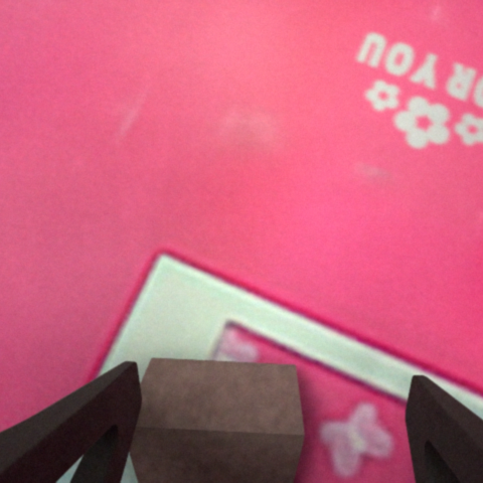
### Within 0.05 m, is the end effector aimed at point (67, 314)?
No

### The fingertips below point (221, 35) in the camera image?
Yes.

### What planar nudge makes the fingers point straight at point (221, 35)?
Translate 0.022 m to the left and 0.083 m up.

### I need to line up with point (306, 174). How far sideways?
Roughly 0.009 m to the right.

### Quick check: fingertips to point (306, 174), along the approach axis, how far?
Something like 0.057 m.

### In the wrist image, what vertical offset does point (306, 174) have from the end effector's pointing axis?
Offset is 0.040 m up.

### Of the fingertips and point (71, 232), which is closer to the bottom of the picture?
The fingertips are closer to the bottom edge than point (71, 232).

